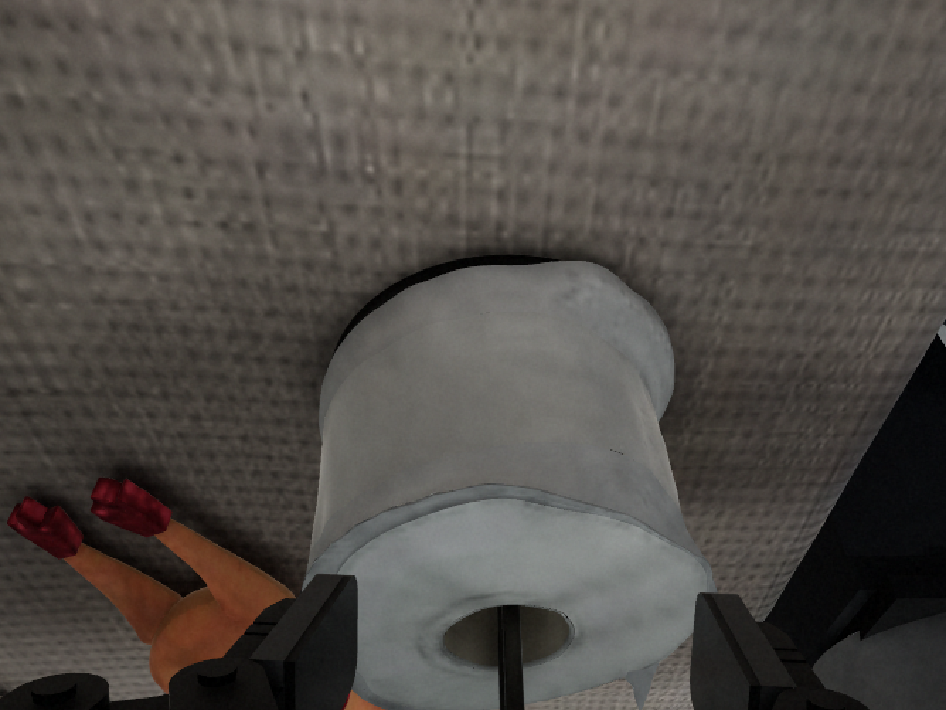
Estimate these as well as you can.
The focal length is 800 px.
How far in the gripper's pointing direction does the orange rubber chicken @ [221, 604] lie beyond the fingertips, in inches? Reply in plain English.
The approach-axis offset between the TCP and the orange rubber chicken @ [221, 604] is 8.2 inches.
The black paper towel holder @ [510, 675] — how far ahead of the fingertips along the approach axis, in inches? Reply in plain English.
Ignoring sideways offset, the black paper towel holder @ [510, 675] is ahead of the fingertips along the gripper's pointing direction by 2.4 inches.
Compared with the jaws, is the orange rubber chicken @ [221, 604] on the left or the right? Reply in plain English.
With the gripper as reference, the orange rubber chicken @ [221, 604] sits to the left.
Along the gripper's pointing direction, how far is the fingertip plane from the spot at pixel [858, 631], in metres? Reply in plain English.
Only counting the approach direction, the spot at pixel [858, 631] is forward of the fingertip plane by 0.304 metres.
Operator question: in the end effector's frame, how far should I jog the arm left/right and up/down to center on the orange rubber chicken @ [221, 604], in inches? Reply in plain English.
To line the gripper up with the orange rubber chicken @ [221, 604] in its own frame, it should move 5.8 inches to the left and 3.3 inches down.
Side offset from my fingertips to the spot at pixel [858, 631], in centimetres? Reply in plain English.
For the fingers to line up with the spot at pixel [858, 631], the hand should shift 18.7 centimetres to the right.
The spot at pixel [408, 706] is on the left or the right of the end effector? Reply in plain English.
Aligning the TCP with the spot at pixel [408, 706] requires a shift to the left.
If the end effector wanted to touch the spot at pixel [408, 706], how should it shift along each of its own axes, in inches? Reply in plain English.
In the end effector's own frame, reaching the spot at pixel [408, 706] takes a move of 1.7 inches to the left, 3.2 inches down and 4.5 inches forward.
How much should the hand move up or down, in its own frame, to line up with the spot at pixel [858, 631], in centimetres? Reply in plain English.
The TCP, moving up or down in the gripper's own frame to center on the spot at pixel [858, 631], needs to go 13.7 centimetres down.
